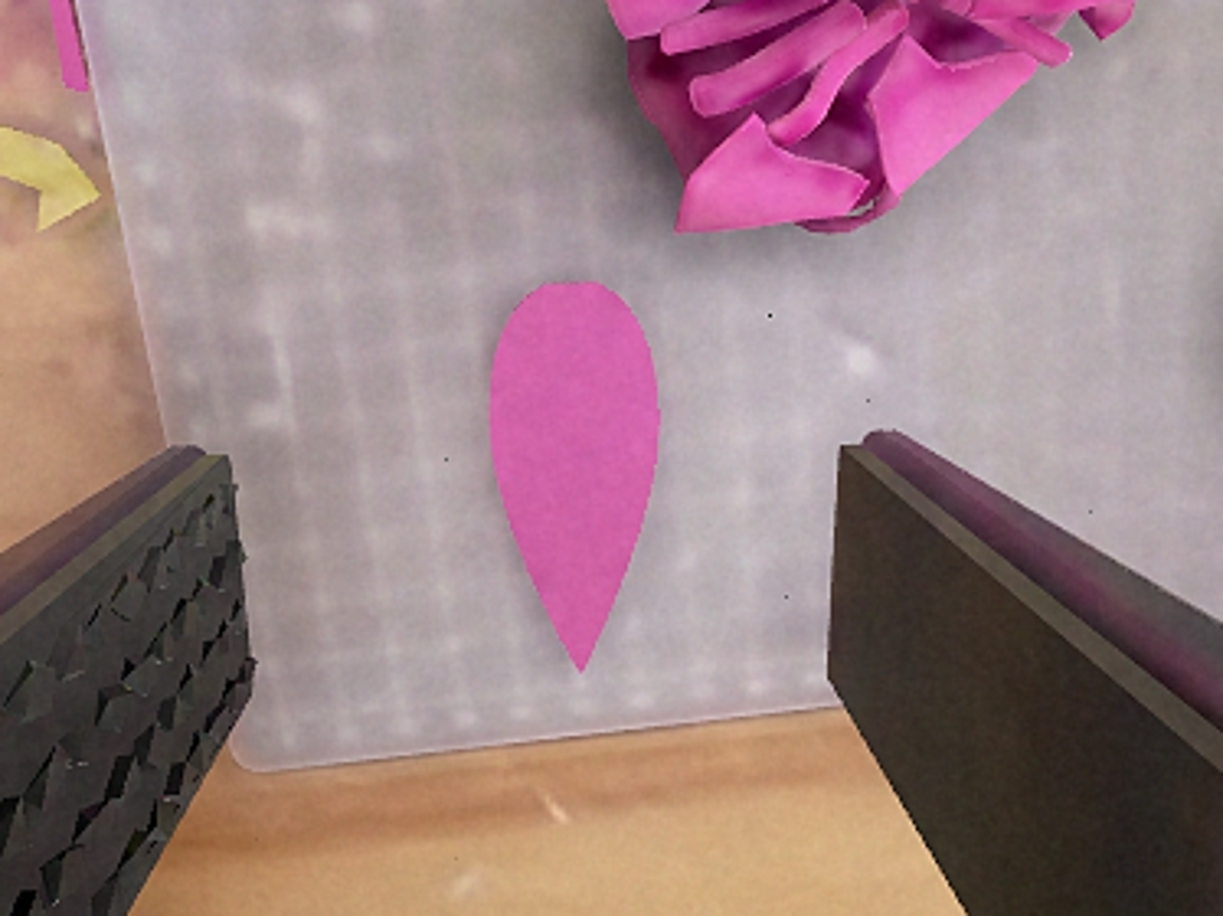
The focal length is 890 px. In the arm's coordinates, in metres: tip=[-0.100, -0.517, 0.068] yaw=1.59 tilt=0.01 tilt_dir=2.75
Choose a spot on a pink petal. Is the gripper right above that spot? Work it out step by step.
Pink petal: at (583, 430)
Where the gripper would land: (538, 428)
Gap right in the picture: about 0.007 m
Gap up in the picture: about -0.001 m
Picture right, in the arm's axes = (cos(yaw), sin(yaw)) = (cos(1.59), sin(1.59)) = (-0.019, 1.000)
Picture up, in the arm's axes = (-sin(yaw), cos(yaw)) = (-1.000, -0.019)
Move = gap right * picture right + gap up * picture up = 0.007 * (-0.019, 1.000) + (-0.001) * (-1.000, -0.019) = (0.001, 0.007) m
Target = tip + move = (-0.100, -0.517) + (0.001, 0.007) = (-0.099, -0.510) m
Length of the move = sqrt(0.001^2 + 0.007^2) = 0.007 m
Lined up (within 0.02 m)? 0.007 < 0.02, so yes
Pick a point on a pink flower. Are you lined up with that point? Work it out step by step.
Pink flower: at (874, 4)
Where the gripper would land: (538, 428)
Gap right in the picture: about 0.039 m
Gap up in the picture: about 0.056 m
Picture right, in the arm's axes = (cos(yaw), sin(yaw)) = (cos(1.59), sin(1.59)) = (-0.019, 1.000)
Picture up, in the arm's axes = (-sin(yaw), cos(yaw)) = (-1.000, -0.019)
Move = gap right * picture right + gap up * picture up = 0.039 * (-0.019, 1.000) + 0.056 * (-1.000, -0.019) = (-0.057, 0.038) m
Target = tip + move = (-0.100, -0.517) + (-0.057, 0.038) = (-0.157, -0.479) m
Length of the move = sqrt((-0.057)^2 + 0.038^2) = 0.069 m
Lined up (within 0.02 m)? 0.069 >= 0.02, so no
